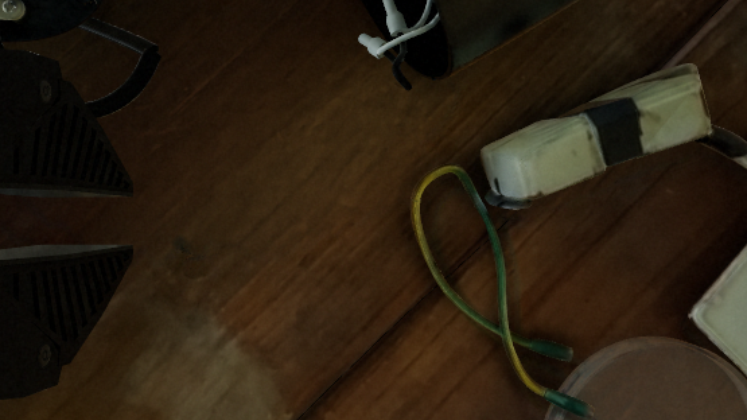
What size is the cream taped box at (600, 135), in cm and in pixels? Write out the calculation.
Real size ≈ 9.6 cm
Endpoints: (488, 181), (703, 94)
Size in pixels = √((703 - 488)² + (181 - 94)²) = 232 px
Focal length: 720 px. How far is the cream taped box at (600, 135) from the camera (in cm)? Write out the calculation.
Depth = focal length · real size / size in pixels = 720 · 9.6 / 232 = 29.8 cm
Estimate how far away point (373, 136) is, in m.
0.33
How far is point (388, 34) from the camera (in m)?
0.33
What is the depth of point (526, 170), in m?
0.29
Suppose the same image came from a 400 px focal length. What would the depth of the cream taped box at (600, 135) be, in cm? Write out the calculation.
Depth = focal length · real size / size in pixels = 400 · 9.6 / 232 = 16.6 cm
